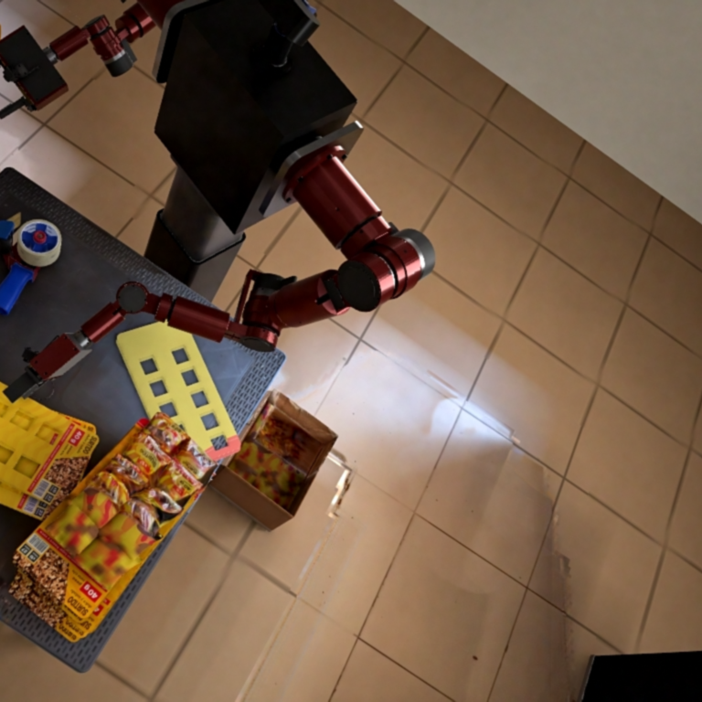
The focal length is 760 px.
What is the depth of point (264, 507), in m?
2.249
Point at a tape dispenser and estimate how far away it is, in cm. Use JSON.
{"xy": [14, 248], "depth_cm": 168.7}
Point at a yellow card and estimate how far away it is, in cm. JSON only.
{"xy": [52, 473], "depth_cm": 143.9}
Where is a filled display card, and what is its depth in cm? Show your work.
Pixel: (145, 476)
Endpoints: (47, 588), (190, 437)
Span in the image = sqrt((190 - 47)^2 + (588 - 437)^2) = 208 px
Physical span ≈ 35.9 cm
Distance = focal length * physical span / span in the image = 760 * 35.9 / 208 = 131.2 cm
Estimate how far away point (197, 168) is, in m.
1.524
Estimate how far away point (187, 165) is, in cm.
154.8
